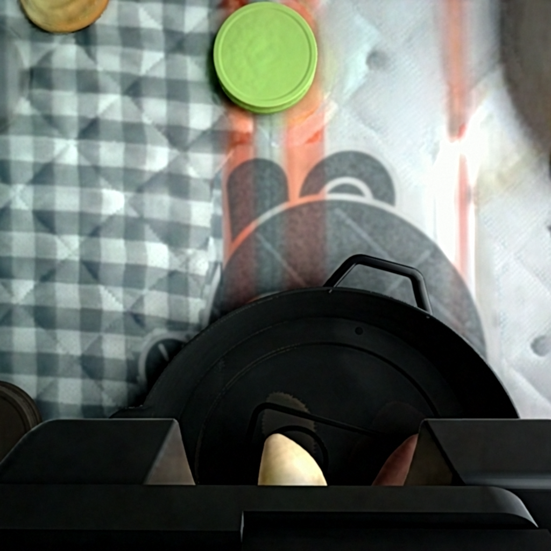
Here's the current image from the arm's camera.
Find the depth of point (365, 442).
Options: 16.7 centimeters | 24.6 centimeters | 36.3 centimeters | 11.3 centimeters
16.7 centimeters
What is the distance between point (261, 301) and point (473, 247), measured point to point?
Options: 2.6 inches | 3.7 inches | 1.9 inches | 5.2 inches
3.7 inches
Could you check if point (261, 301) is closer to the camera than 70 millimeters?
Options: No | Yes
No
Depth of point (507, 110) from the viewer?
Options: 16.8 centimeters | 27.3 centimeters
16.8 centimeters
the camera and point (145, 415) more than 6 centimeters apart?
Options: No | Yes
Yes
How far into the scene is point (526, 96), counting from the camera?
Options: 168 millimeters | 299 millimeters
168 millimeters
